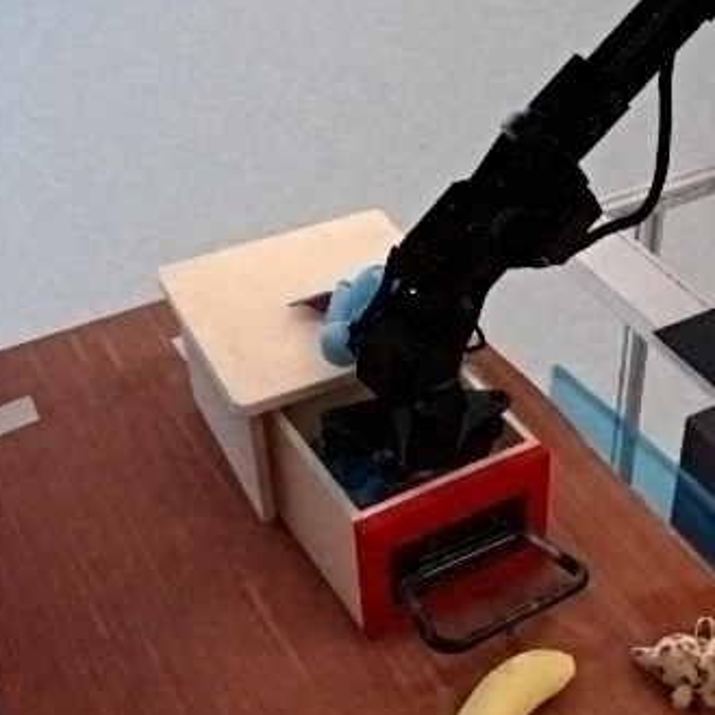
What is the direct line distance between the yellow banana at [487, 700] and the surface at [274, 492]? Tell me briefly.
I'd say 207 mm.

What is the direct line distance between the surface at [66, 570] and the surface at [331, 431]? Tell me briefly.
I'd say 200 mm.

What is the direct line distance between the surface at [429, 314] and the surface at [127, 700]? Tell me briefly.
I'd say 266 mm.

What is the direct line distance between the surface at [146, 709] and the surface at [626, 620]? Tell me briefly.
I'd say 264 mm.

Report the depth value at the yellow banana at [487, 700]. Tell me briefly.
The camera is 621 mm from the yellow banana at [487, 700].

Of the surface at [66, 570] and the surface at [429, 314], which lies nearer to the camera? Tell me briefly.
It looks like the surface at [429, 314] is nearer.

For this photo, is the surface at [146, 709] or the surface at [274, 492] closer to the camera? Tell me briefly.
The surface at [146, 709] is nearer.

